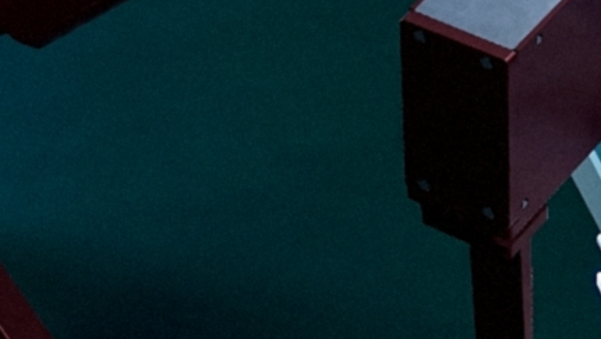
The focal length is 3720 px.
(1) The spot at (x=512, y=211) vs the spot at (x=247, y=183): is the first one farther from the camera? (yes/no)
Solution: No.
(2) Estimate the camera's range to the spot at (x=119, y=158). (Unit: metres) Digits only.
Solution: 2.85
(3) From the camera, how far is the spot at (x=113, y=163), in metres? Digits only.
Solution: 2.85
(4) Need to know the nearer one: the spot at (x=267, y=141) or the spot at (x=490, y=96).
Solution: spot at (x=490, y=96)
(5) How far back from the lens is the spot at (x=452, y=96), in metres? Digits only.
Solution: 1.27
